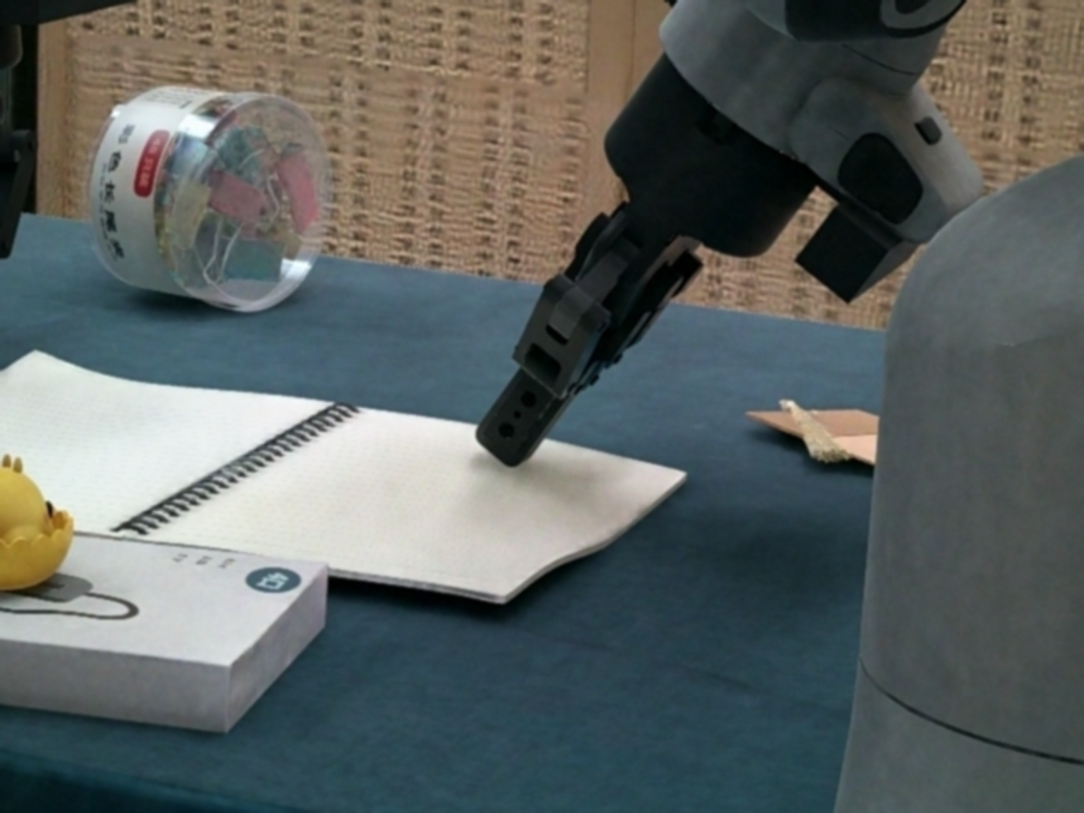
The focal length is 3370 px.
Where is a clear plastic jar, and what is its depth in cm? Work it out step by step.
Pixel: (147, 123)
Opposite edges: (134, 285), (165, 86)
Size in pixels = √((165 - 134)² + (285 - 86)²) = 201 px
Physical size ≈ 9.4 cm
Depth = focal length · physical size / size in pixels = 3370 · 9.4 / 201 = 157.6 cm
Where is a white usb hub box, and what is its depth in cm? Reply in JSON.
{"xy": [235, 610], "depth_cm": 107.5}
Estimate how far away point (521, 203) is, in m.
2.318
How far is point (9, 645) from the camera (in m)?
1.038
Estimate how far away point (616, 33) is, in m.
2.252
